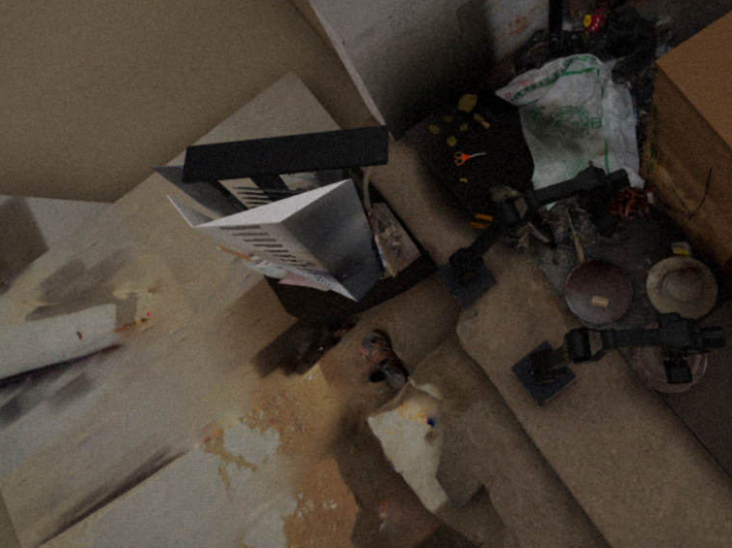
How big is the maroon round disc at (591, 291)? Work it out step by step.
True size ~ 20.3 cm
Edges: (565, 291), (632, 291)
Size in pixels = 632 - 565 = 67 px
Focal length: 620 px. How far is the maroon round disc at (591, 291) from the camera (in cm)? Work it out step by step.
Depth = focal length * true size / size in pixels = 620 * 20.3 / 67 = 187.9 cm
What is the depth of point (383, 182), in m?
2.299
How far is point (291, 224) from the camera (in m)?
1.471
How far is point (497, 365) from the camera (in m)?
1.978
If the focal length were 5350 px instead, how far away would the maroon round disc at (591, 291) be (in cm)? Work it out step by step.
Depth = focal length * true size / size in pixels = 5350 * 20.3 / 67 = 1621.0 cm
